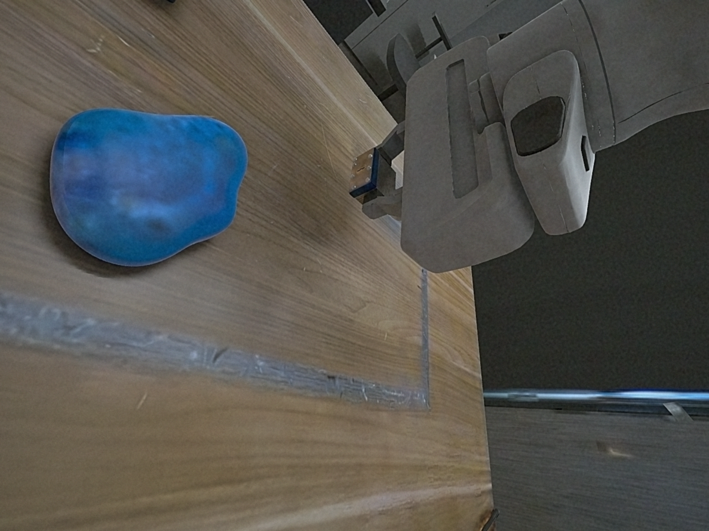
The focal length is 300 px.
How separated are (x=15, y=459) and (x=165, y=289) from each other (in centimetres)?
9.8

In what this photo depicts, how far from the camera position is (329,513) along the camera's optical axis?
0.249m

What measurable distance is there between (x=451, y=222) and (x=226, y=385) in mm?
184

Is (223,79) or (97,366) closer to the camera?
(97,366)

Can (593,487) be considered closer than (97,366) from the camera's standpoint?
No

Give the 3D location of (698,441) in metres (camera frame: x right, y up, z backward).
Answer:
(1.243, -0.637, -1.092)

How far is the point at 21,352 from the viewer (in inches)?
5.57

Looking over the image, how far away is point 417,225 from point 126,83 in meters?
0.221

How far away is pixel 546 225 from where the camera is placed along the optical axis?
175mm

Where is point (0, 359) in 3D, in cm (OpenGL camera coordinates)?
(-16.0, -4.2, -13.6)

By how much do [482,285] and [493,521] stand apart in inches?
58.65

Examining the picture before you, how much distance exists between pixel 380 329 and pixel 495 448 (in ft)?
5.002

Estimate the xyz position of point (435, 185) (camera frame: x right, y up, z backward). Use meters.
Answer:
(0.054, 0.053, -0.199)

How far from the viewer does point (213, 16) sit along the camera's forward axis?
280mm

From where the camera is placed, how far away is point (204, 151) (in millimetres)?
197

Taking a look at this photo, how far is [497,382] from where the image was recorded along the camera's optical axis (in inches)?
60.92

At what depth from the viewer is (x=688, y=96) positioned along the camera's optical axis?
0.149m

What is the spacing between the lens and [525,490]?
1337 mm

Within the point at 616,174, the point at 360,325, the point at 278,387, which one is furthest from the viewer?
the point at 616,174

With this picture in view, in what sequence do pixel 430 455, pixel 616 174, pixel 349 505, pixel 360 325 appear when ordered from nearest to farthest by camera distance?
pixel 349 505, pixel 360 325, pixel 430 455, pixel 616 174

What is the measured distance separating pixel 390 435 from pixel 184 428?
0.733 ft

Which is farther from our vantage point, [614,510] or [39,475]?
[614,510]

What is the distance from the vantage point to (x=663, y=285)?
1279mm
